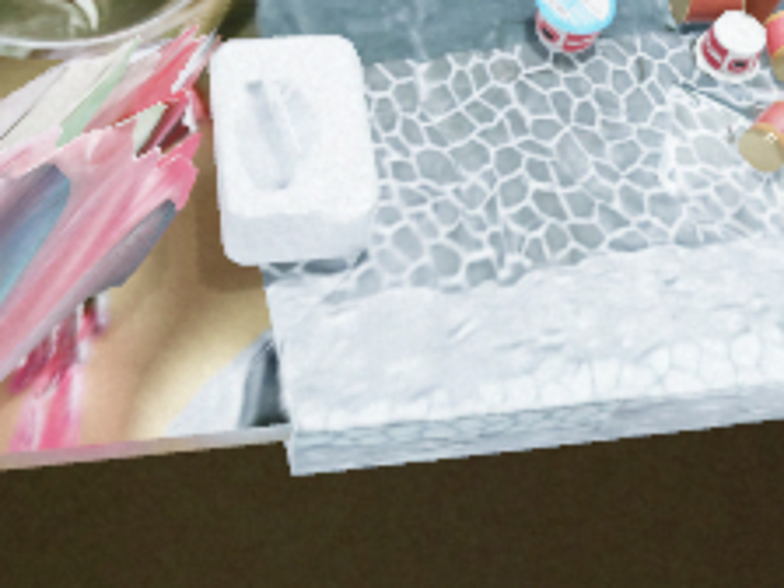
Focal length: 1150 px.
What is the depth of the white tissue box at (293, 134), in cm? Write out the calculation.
Physical span ≈ 19.3 cm
Opposite edges: (286, 38), (303, 258)
Span in the image = sqrt((303 - 286)^2 + (258 - 38)^2) = 221 px
Distance from the camera = focal length * physical span / span in the image = 1150 * 19.3 / 221 = 100.4 cm
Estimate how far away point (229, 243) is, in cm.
96.9
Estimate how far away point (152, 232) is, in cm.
90.4
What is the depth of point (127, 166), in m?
0.910
